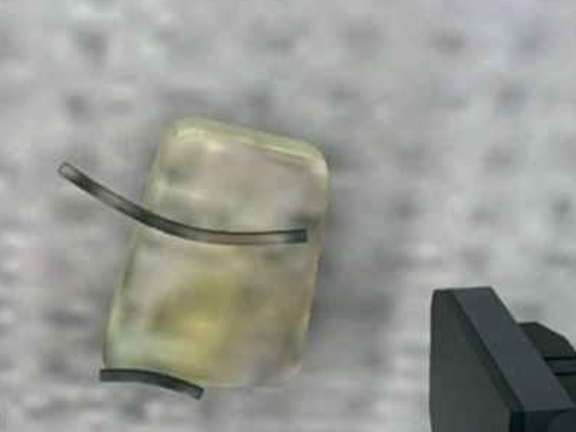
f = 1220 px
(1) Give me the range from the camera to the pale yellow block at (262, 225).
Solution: I'd estimate 16 cm.
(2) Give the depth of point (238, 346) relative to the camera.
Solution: Approximately 17 cm.
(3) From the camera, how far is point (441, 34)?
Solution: The camera is 16 cm from point (441, 34).
